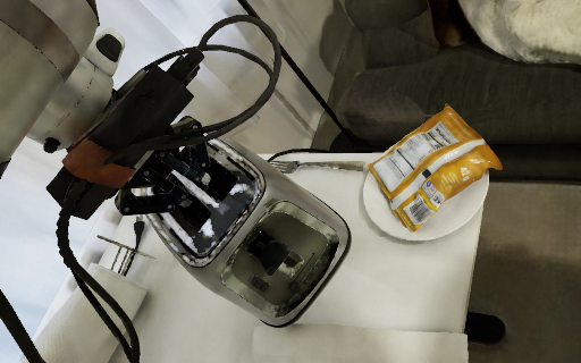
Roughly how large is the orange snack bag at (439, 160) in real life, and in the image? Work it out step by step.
Real size ≈ 14.6 cm
Edge pixels: (389, 197), (477, 133)
Apparent size = √((477 - 389)² + (197 - 133)²) = 109 px
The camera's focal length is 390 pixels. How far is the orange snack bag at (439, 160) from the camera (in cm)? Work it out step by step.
Distance from the camera = focal length · real size / apparent size = 390 · 14.6 / 109 = 52.2 cm
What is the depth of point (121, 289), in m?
0.710
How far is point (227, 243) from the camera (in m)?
0.405
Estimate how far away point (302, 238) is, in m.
0.467
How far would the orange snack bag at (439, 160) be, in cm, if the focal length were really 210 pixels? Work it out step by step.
Distance from the camera = focal length · real size / apparent size = 210 · 14.6 / 109 = 28.1 cm
